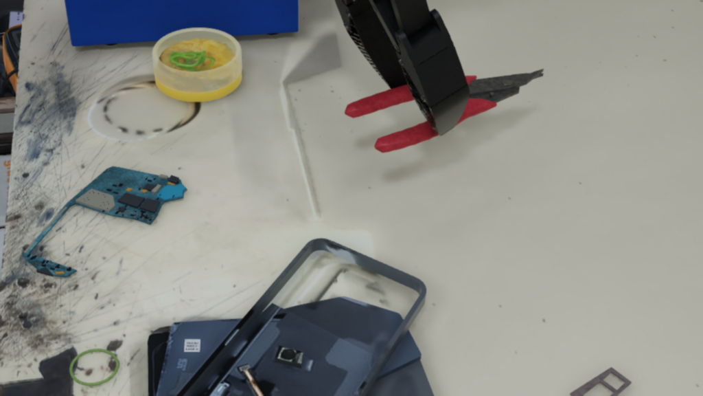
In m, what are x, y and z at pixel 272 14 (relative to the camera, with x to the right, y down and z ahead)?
(-0.063, -0.146, 0.866)

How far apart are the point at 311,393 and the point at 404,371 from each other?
0.055 meters

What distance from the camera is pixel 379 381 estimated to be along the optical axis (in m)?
0.596

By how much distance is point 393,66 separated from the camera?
70.8cm

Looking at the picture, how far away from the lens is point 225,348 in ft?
1.968

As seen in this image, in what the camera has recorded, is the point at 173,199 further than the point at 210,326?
Yes

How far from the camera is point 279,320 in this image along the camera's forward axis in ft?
2.043

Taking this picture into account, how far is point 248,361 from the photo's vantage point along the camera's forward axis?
0.598m

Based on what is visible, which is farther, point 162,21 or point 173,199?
point 162,21

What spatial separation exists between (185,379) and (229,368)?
24 millimetres

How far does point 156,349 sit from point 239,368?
0.172 feet

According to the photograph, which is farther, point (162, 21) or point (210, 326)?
point (162, 21)

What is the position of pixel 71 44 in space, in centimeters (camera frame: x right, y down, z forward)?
(-21.9, -12.0, 85.2)

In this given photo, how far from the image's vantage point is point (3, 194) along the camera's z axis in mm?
845

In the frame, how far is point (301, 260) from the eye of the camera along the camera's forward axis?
2.162 ft

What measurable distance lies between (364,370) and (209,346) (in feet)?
0.289

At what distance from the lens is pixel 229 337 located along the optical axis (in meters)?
0.603

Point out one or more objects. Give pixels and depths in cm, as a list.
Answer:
- blue circuit board [110,195]: 72.0 cm
- dark phone component [343,319]: 62.7 cm
